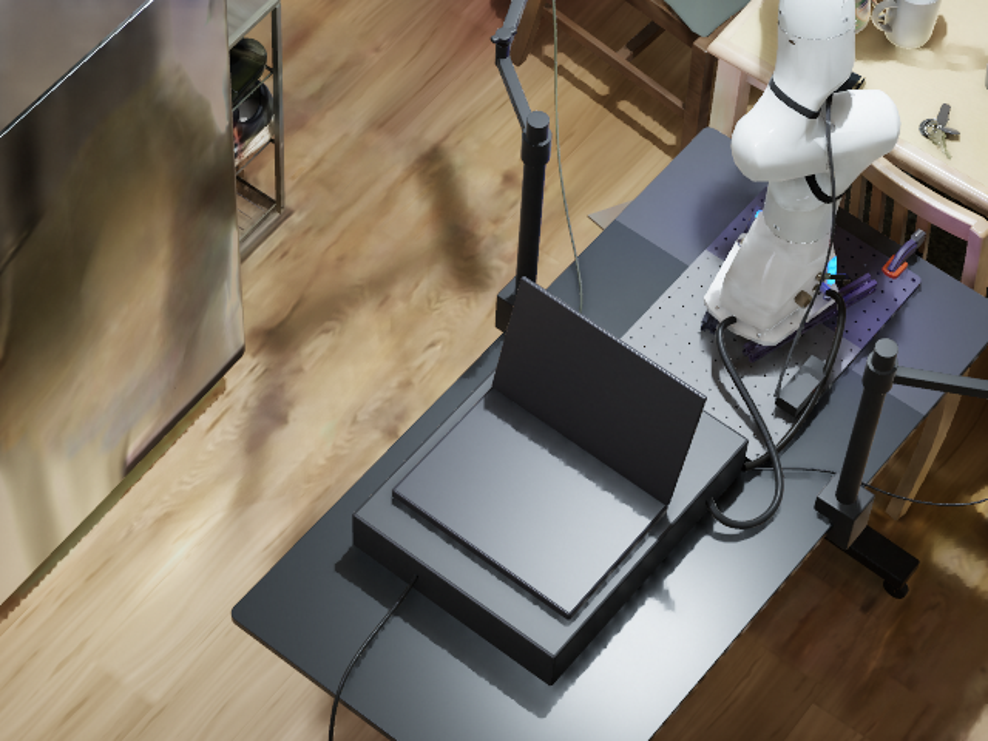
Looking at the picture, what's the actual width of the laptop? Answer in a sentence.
I'd put it at 0.33 metres.
